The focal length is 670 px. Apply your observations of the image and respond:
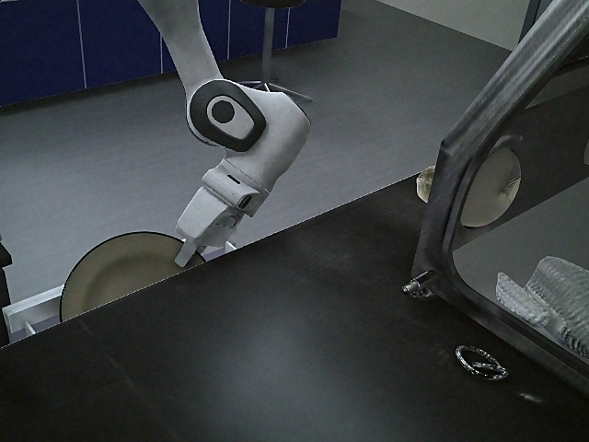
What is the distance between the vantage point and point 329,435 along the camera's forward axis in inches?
28.30

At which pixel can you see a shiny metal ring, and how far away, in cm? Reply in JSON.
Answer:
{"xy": [504, 371], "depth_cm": 79.9}

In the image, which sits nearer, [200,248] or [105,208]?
[200,248]

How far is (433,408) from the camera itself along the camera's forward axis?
0.76 m

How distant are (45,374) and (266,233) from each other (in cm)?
161.6

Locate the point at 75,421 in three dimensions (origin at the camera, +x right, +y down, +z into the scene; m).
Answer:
(-0.233, 0.212, 0.705)

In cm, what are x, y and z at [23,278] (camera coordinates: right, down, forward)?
(-83.2, 17.7, 204.3)

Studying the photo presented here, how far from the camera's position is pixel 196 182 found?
2601 mm

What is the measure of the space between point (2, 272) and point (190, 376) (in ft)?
1.12

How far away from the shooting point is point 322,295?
2.995 feet

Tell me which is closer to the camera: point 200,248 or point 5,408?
point 5,408

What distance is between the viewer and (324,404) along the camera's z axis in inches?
29.65

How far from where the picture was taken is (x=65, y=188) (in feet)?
8.16

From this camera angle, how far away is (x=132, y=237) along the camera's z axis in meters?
1.00

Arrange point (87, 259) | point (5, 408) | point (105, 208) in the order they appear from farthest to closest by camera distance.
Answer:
1. point (105, 208)
2. point (87, 259)
3. point (5, 408)

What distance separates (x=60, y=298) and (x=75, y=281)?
0.04 m

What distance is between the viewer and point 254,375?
78.1cm

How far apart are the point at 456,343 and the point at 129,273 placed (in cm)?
48.8
